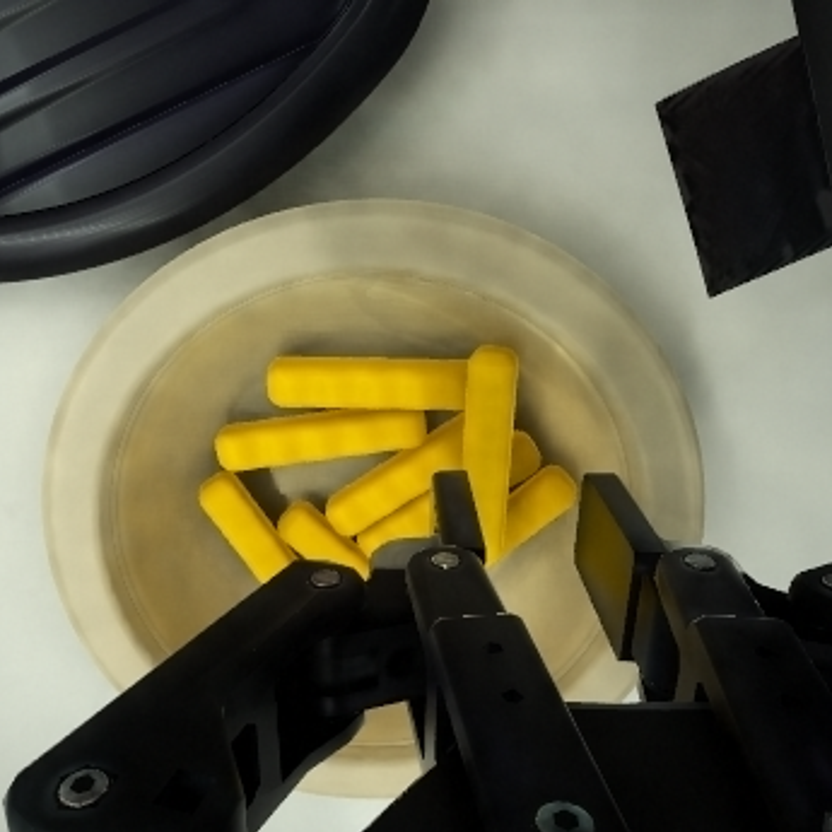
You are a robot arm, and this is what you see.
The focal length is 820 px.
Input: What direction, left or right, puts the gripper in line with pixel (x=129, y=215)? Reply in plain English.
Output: To bring the tool in line with pixel (x=129, y=215), nudge it left.
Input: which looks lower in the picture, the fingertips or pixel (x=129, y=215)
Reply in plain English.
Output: In the picture, the fingertips appear lower than pixel (x=129, y=215).
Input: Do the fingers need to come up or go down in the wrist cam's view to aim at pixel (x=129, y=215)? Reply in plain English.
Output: To point straight at pixel (x=129, y=215), the robot's hand shifts in its camera picture up.
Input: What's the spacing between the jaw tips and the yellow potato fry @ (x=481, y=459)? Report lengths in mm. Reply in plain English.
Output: The gap between the jaw tips and the yellow potato fry @ (x=481, y=459) is about 29 millimetres.
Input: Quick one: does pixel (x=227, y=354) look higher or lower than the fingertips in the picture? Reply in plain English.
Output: Pixel (x=227, y=354) is higher in the picture.
